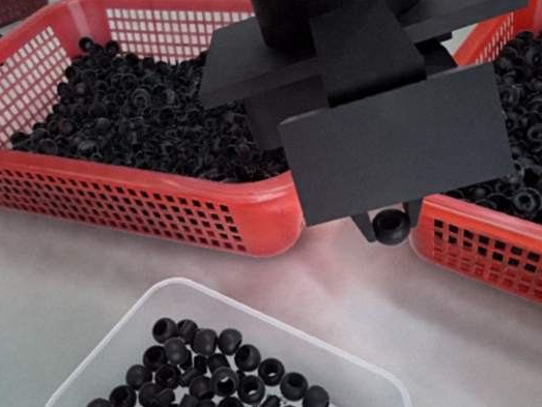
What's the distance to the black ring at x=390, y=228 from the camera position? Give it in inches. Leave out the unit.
9.7
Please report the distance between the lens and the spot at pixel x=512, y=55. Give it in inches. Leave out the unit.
18.4
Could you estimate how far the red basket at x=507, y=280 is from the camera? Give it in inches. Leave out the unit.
14.4
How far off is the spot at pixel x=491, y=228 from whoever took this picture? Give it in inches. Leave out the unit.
11.5
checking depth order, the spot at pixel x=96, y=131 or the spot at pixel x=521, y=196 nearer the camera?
spot at pixel x=521, y=196
